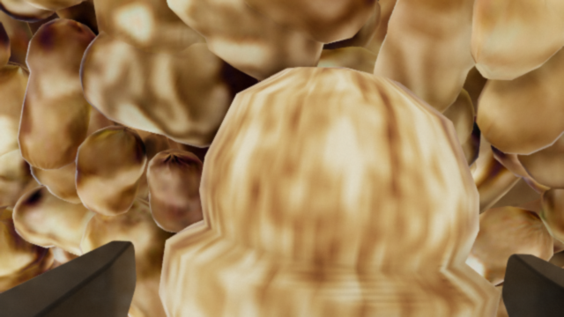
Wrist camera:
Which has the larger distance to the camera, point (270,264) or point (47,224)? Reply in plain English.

Looking at point (270,264) and point (47,224), the one further back is point (47,224).

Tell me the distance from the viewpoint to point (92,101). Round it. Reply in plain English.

Point (92,101) lies at roughly 5 inches from the camera.

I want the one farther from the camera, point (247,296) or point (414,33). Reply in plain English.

From the camera's viewpoint, the farther of point (247,296) and point (414,33) is point (414,33).

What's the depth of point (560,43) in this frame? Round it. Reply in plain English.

The estimated depth of point (560,43) from the camera is 3 inches.

